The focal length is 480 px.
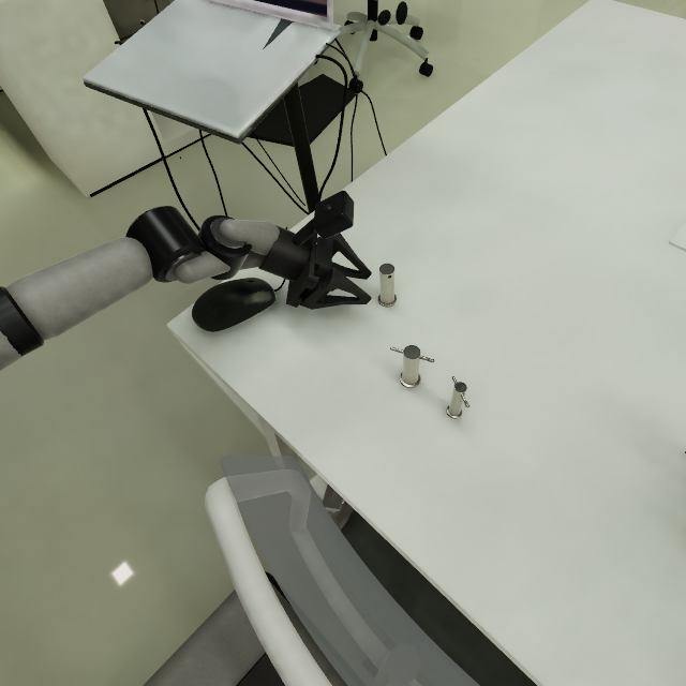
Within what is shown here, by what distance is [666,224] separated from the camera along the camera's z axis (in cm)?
70.0

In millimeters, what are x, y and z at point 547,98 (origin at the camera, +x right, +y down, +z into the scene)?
(377, -453, 890)

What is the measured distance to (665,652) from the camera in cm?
42.9

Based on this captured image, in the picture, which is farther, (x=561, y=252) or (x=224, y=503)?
(x=561, y=252)

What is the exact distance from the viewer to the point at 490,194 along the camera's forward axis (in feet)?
2.507

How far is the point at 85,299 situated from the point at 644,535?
592mm

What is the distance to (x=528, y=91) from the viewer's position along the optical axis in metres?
0.906

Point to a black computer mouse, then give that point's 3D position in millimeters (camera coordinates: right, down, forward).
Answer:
[227,300], at (-153, -56, 640)

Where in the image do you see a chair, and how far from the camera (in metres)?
(402, 17), 1.906 metres

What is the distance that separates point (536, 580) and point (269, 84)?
69.3 centimetres

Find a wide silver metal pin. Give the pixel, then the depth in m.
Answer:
[388,279], 0.615 m

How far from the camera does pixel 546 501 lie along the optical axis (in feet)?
1.662

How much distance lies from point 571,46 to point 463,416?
2.837ft

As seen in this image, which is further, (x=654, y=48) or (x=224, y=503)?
(x=654, y=48)

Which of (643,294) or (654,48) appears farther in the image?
(654,48)

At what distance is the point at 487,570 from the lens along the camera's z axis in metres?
0.476

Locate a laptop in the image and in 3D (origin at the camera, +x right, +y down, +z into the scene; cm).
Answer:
(235, 87), at (-15.3, -36.3, 68.5)

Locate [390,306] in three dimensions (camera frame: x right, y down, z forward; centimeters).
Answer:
(6.5, -5.1, 65.8)

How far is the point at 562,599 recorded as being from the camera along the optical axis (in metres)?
0.457

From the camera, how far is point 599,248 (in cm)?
68.6

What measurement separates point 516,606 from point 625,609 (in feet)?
0.325
